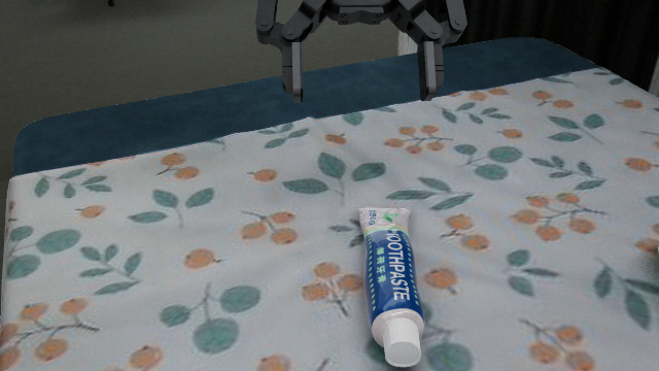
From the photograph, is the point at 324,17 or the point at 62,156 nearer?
the point at 324,17

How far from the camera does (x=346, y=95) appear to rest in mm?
790

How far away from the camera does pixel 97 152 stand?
0.694 meters

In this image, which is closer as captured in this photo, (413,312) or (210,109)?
(413,312)

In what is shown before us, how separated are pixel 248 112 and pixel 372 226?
0.893 feet

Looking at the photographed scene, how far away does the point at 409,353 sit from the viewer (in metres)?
0.424

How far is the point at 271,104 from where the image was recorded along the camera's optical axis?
0.775 meters

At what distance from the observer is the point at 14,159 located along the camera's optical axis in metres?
0.686

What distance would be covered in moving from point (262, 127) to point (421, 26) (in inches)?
12.04

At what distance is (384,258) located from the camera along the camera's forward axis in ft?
1.619

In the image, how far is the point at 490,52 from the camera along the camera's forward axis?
0.888m

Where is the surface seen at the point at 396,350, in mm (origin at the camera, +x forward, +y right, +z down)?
(423, 43, 106)

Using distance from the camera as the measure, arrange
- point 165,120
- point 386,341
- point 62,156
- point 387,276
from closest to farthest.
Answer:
1. point 386,341
2. point 387,276
3. point 62,156
4. point 165,120

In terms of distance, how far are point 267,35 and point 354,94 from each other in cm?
34.2

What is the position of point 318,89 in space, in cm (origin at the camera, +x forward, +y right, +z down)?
(80.6, -1.3, -11.8)

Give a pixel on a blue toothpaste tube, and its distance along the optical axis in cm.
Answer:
[390, 229], 53.8 cm

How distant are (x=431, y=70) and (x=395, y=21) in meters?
0.055

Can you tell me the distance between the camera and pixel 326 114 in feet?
2.459
